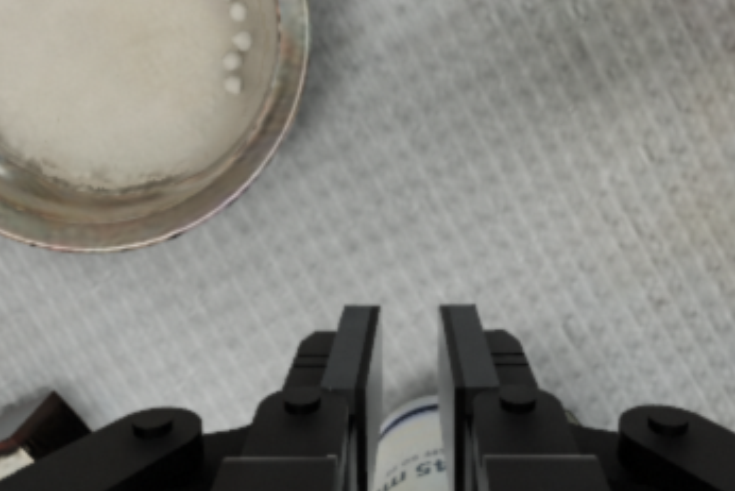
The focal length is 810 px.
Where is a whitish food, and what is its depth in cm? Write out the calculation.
Location: (96, 30)
Edges: (51, 30), (156, 23)
Apparent size = sqrt((156 - 51)**2 + (30 - 23)**2) = 105 px
Actual size ~ 3.3 cm
Distance from the camera = focal length * actual size / apparent size = 810 * 3.3 / 105 = 25.5 cm
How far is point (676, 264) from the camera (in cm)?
29.2
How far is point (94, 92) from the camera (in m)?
0.26
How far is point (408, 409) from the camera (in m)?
0.29
